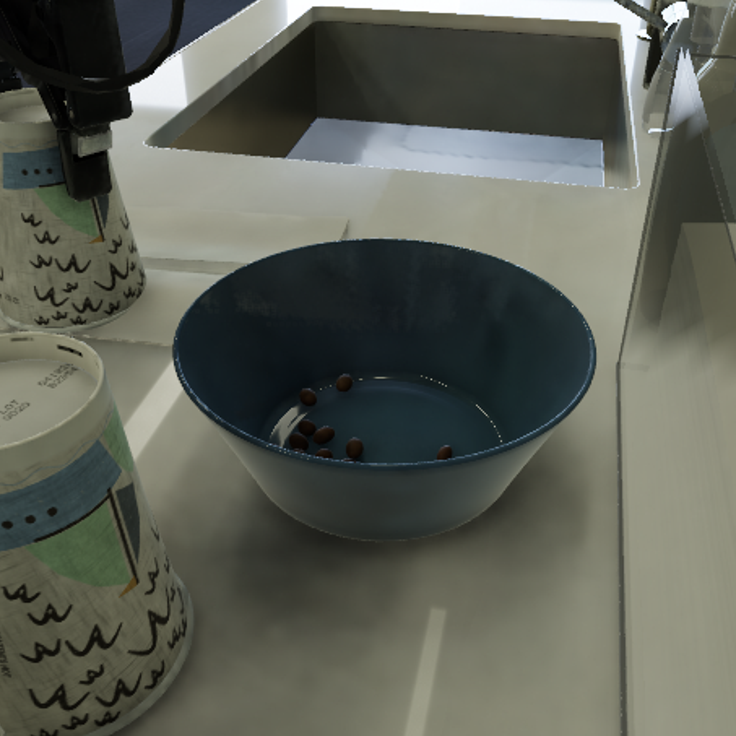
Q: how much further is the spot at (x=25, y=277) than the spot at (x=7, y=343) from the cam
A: 19 centimeters
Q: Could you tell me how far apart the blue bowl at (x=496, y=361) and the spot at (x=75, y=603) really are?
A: 23 centimeters
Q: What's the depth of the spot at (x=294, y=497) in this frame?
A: 34 centimeters
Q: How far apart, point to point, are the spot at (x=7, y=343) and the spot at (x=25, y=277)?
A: 21 centimeters
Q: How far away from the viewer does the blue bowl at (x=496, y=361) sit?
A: 42 centimeters
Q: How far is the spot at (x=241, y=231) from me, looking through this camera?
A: 59 centimeters
